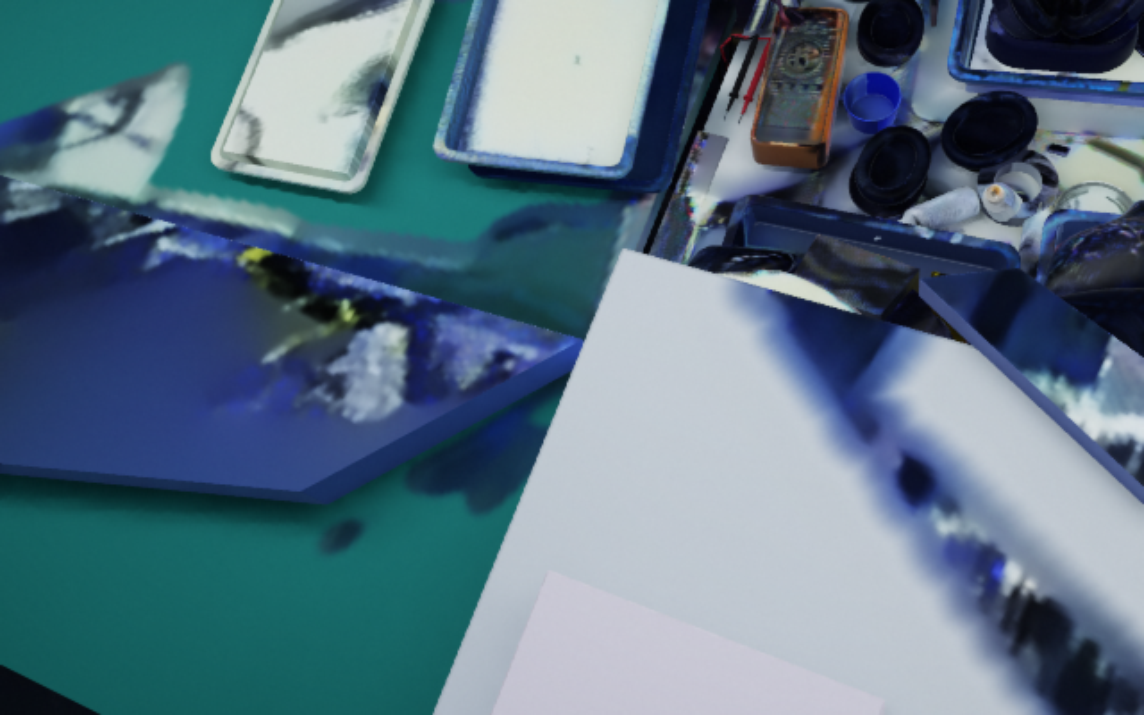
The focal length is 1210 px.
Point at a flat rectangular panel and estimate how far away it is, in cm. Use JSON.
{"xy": [1043, 353], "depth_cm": 106.4}
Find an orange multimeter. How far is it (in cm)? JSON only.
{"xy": [799, 118], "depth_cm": 139.8}
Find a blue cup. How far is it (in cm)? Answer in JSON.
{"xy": [874, 95], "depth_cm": 144.2}
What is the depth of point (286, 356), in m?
1.46
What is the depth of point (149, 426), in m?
1.47
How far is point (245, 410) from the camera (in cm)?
144.9
